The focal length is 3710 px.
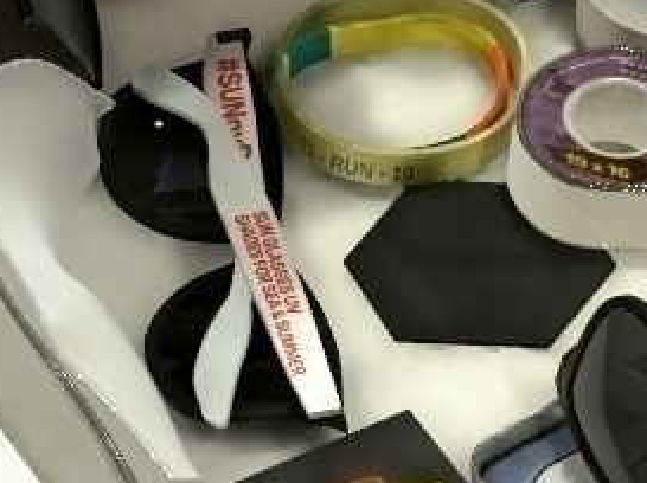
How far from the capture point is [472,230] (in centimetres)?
98.2

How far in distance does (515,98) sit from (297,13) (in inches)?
2.96

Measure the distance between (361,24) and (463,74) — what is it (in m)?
0.031

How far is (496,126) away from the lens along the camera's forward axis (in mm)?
994

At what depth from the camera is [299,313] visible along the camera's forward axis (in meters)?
0.934

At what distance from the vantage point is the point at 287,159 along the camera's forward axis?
1.003m

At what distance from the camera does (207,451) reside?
3.074 ft

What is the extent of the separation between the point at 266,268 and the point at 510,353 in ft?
0.224

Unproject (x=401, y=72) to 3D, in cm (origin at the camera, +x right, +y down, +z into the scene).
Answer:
(2.1, -4.7, 102.4)

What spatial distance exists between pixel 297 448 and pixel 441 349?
0.162 ft

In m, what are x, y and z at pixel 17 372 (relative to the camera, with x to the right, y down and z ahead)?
(-0.079, 0.034, 0.955)

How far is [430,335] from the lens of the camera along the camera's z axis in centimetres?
95.8

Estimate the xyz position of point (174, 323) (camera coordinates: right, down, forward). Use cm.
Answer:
(-3.9, 2.1, 95.8)

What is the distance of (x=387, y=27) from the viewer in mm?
1021

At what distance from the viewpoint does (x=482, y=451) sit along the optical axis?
3.033ft

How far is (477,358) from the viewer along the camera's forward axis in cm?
95.6
